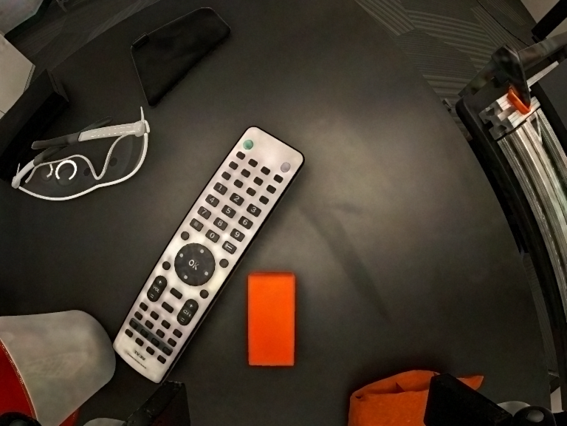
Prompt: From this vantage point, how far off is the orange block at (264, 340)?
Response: 164mm

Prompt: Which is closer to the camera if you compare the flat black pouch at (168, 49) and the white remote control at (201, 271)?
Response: the white remote control

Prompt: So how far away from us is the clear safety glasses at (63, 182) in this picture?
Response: 201mm

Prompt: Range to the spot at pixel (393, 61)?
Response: 229mm

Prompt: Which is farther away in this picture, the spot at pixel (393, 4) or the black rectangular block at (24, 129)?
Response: the spot at pixel (393, 4)

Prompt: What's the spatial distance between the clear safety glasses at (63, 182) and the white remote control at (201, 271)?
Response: 168mm

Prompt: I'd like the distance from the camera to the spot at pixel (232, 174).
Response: 188mm

